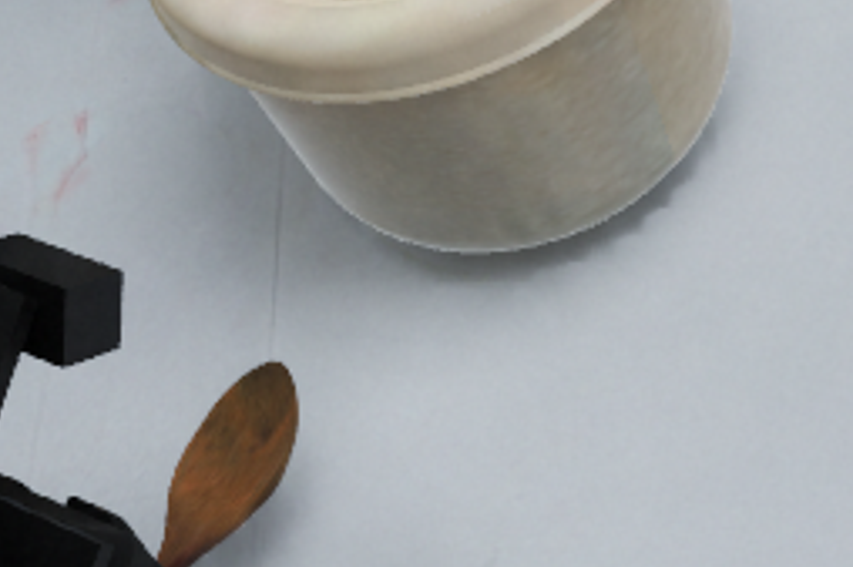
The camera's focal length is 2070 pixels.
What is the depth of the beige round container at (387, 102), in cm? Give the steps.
True span: about 20.3 cm
Edges: (151, 6), (731, 6)
Span in pixels = 731 - 151 = 580 px
Distance = focal length * true span / span in pixels = 2070 * 20.3 / 580 = 72.5 cm
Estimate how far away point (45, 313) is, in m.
0.58
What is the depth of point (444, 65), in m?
0.65
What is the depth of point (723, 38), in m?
0.76
